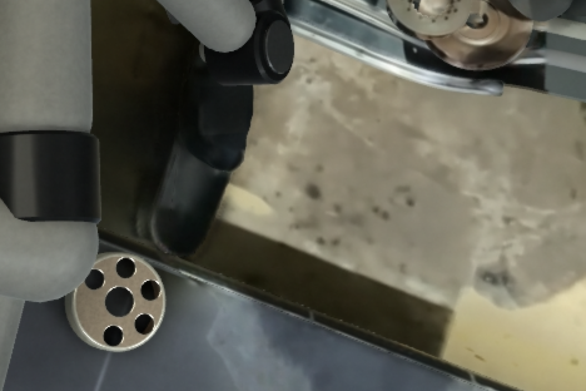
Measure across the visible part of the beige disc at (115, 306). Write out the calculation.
Real size ~ 10.5 cm
Edges: (87, 343), (148, 264)
Apparent size = sqrt((148 - 87)**2 + (343 - 264)**2) = 100 px
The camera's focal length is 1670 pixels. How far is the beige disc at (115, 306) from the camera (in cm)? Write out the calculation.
Depth = focal length * real size / apparent size = 1670 * 10.5 / 100 = 175.3 cm
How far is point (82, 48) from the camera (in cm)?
116.7
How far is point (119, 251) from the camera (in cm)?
178.8
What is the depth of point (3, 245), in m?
1.119
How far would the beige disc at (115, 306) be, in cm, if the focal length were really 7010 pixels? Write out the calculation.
Depth = focal length * real size / apparent size = 7010 * 10.5 / 100 = 736.0 cm
